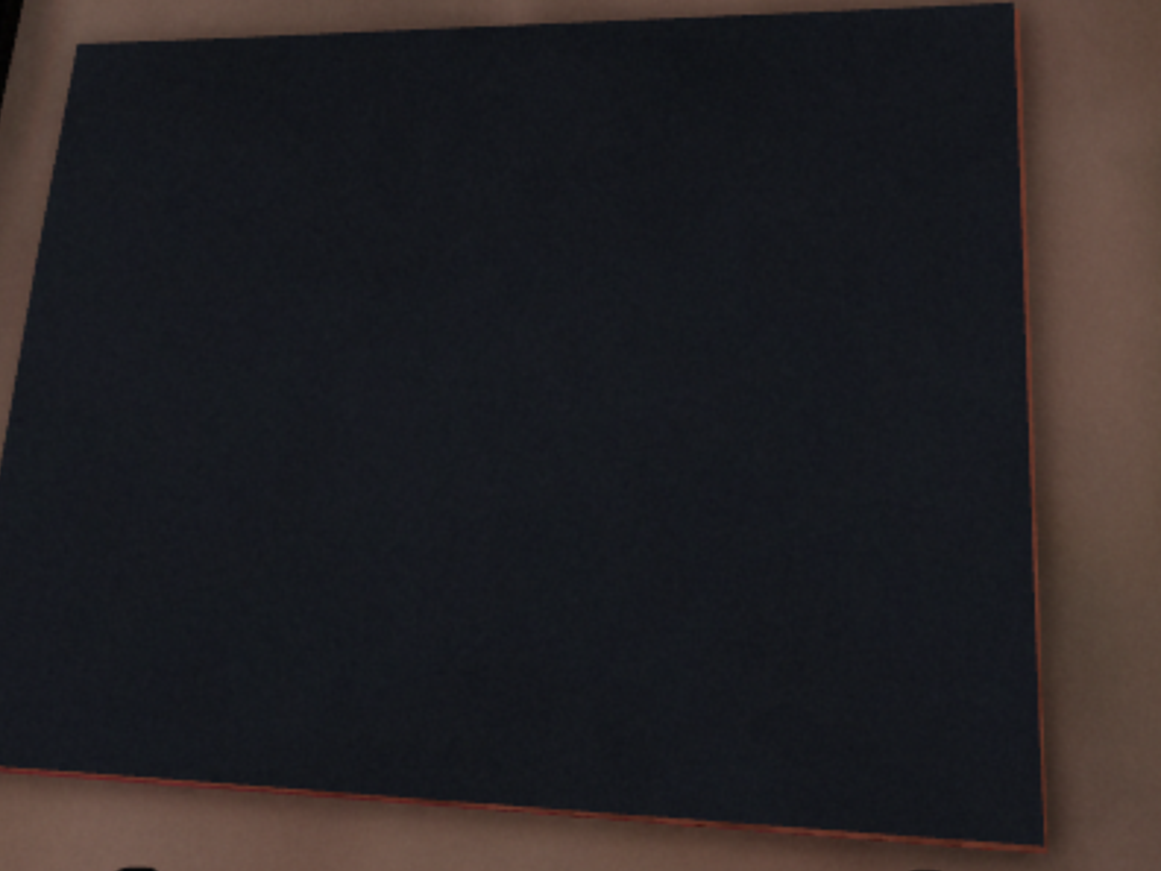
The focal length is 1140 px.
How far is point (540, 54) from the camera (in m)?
0.355
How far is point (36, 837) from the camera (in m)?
0.325
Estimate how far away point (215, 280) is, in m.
0.354
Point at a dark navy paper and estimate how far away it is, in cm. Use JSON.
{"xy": [590, 368], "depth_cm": 32.7}
